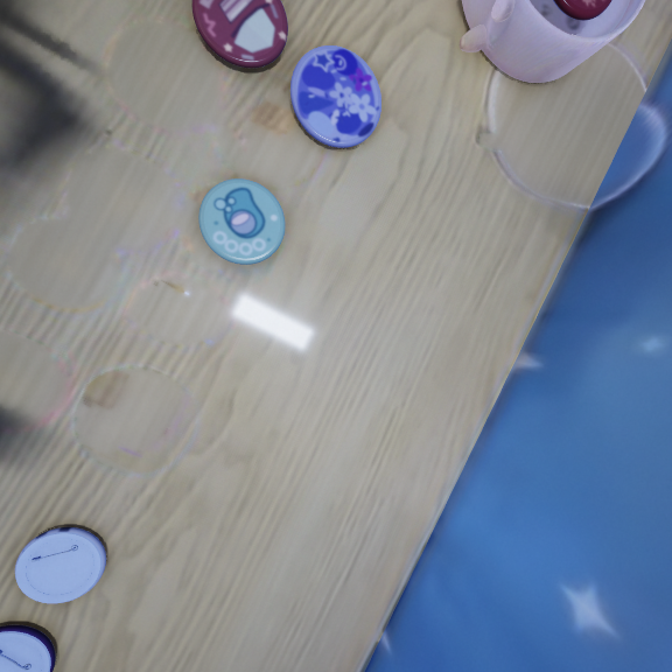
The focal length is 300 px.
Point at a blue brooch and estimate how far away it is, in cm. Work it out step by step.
Pixel: (251, 221)
Opposite edges: (212, 250), (270, 192)
Apparent span = √((270 - 212)² + (250 - 192)²) = 82 px
True span ≈ 4.9 cm
Depth = focal length · true span / apparent span = 300 · 4.9 / 82 = 17.9 cm
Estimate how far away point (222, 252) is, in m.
0.178
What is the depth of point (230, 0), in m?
0.167
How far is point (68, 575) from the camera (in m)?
0.174
